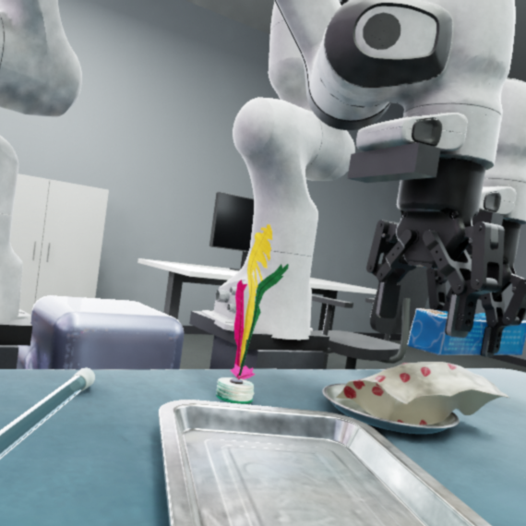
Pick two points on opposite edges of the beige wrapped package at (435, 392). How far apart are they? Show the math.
Physical span ≈ 15.6 cm
Opposite edges: (338, 398), (498, 389)
Apparent span = √((498 - 338)² + (398 - 389)²) = 160 px
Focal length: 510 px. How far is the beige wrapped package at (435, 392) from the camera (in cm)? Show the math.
Distance = focal length × physical span / apparent span = 510 × 15.6 / 160 = 49.7 cm
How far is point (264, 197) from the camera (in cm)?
84.9
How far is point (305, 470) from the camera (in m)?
0.369
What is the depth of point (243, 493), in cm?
32.1
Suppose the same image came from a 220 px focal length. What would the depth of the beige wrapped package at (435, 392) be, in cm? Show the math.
Distance = focal length × physical span / apparent span = 220 × 15.6 / 160 = 21.4 cm
